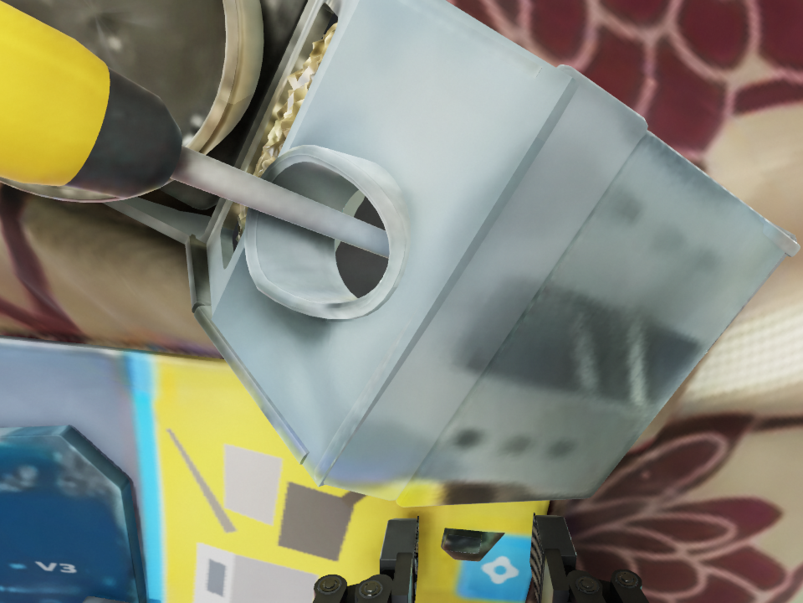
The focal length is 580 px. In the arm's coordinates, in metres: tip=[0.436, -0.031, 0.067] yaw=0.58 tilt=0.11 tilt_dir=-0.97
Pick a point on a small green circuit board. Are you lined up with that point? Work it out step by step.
Small green circuit board: at (457, 543)
Where the gripper would land: (473, 506)
Offset right in the picture ≈ -0.005 m
Offset up in the picture ≈ -0.013 m
Picture right, in the arm's axes = (cos(yaw), sin(yaw)) = (cos(0.58), sin(0.58)) = (0.836, 0.548)
Picture up, in the arm's axes = (-sin(yaw), cos(yaw)) = (-0.548, 0.836)
Move = offset right × picture right + offset up × picture up = -0.005 × (0.836, 0.548) + (-0.013) × (-0.548, 0.836) = (0.003, -0.014) m
New position = tip + move = (0.436, -0.031) + (0.003, -0.014) = (0.439, -0.045) m
Distance to move = √(0.003² + (-0.014)²) = 0.014 m
Lined up (within 0.02 m)? 0.014 < 0.02, so yes
